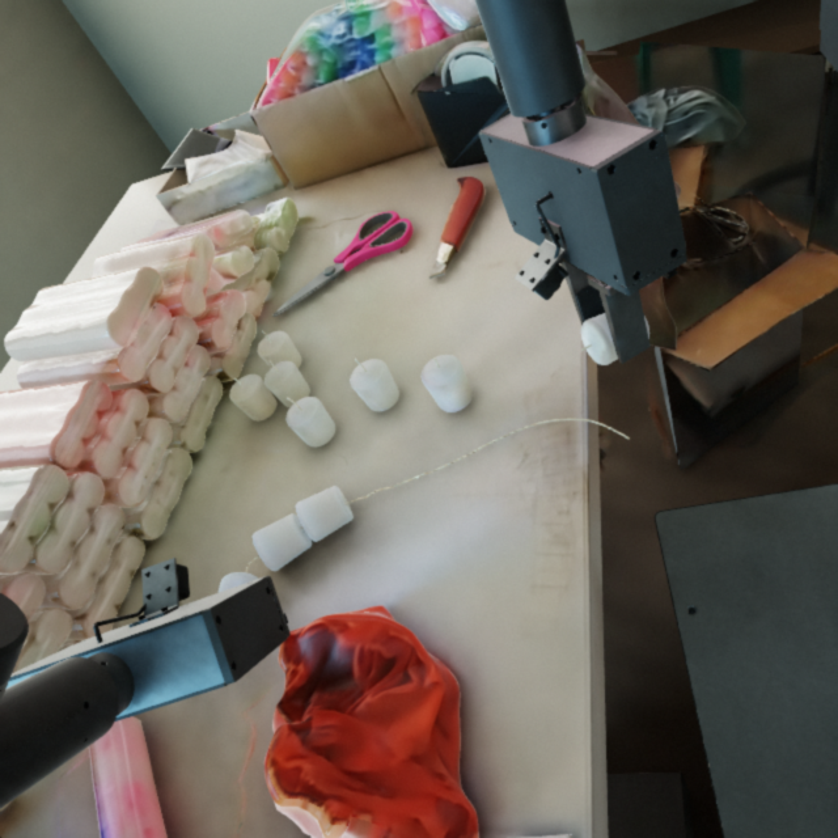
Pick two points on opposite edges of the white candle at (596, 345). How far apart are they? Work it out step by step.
Real span ≈ 3.8 cm
Endpoints: (589, 318), (602, 365)
Apparent span = √((602 − 589)² + (365 − 318)²) = 49 px
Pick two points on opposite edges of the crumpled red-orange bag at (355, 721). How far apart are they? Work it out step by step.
Real span ≈ 12.3 cm
Endpoints: (273, 721), (459, 721)
Apparent span = 459 − 273 = 186 px
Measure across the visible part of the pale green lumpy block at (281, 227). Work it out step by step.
Real span ≈ 4.6 cm
Endpoints: (261, 220), (293, 232)
Apparent span = √((293 − 261)² + (232 − 220)²) = 34 px
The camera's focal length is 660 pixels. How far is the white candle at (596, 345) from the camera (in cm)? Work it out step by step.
Depth = focal length × real span / apparent span = 660 × 3.8 / 49 = 51.2 cm
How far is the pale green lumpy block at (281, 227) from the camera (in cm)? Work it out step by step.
Depth = focal length × real span / apparent span = 660 × 4.6 / 34 = 89.3 cm
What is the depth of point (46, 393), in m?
0.65
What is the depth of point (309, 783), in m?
0.38
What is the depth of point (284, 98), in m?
0.90
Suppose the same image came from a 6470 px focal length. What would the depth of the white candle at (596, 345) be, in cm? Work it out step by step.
Depth = focal length × real span / apparent span = 6470 × 3.8 / 49 = 501.8 cm
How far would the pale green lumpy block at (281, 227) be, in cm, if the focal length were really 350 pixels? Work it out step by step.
Depth = focal length × real span / apparent span = 350 × 4.6 / 34 = 47.4 cm
